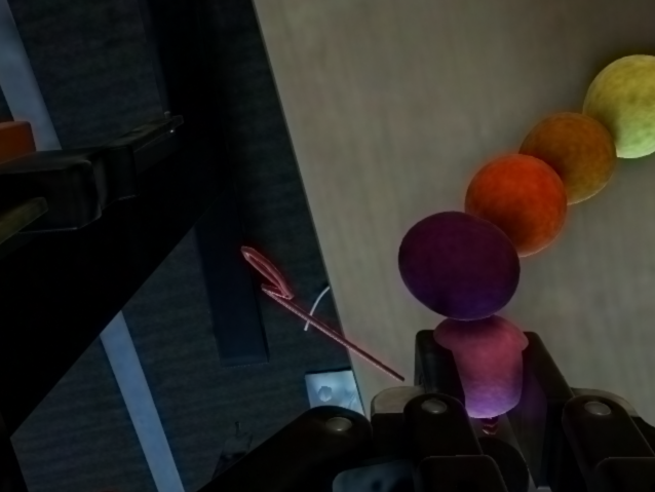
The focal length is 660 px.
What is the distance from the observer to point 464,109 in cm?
20.4

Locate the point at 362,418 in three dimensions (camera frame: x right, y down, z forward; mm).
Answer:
(6, 31, 118)

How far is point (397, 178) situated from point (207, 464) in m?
1.015

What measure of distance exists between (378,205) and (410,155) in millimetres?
19

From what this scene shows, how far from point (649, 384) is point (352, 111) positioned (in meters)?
0.140

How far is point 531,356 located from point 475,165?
0.260 feet

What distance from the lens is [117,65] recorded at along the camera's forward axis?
0.938 metres

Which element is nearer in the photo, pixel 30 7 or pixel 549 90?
pixel 549 90

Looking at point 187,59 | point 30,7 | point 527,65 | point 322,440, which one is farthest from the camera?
point 30,7

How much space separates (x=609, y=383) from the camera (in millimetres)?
227

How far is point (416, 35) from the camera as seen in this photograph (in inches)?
7.81

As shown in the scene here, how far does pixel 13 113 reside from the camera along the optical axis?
3.159 ft

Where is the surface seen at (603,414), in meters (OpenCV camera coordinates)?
(0.050, 0.031, 0.117)

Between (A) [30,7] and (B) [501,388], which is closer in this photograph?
(B) [501,388]

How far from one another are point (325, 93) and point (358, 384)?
0.100m

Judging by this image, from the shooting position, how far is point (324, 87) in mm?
204

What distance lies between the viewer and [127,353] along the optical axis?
1062 millimetres

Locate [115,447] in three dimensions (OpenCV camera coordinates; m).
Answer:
(-0.361, 0.343, 1.115)

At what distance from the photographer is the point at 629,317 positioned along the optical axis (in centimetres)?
22.0

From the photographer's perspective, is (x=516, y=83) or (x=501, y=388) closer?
(x=501, y=388)

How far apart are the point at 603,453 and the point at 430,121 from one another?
124 millimetres

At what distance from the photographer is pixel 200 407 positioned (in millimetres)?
1085

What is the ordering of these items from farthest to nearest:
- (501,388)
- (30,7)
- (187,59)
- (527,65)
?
(30,7) → (187,59) → (527,65) → (501,388)
